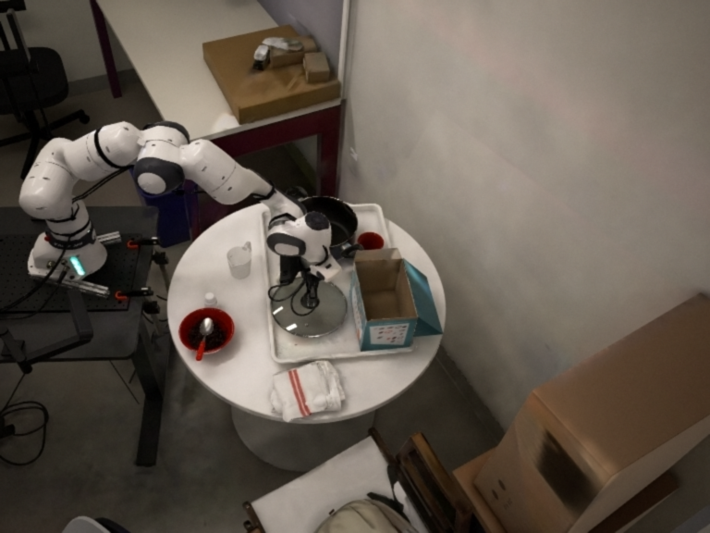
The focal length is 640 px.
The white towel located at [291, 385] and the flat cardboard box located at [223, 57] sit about 1.65 m from each other.
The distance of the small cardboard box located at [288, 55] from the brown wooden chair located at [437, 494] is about 1.91 m.
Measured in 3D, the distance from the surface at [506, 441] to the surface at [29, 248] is 1.55 m.
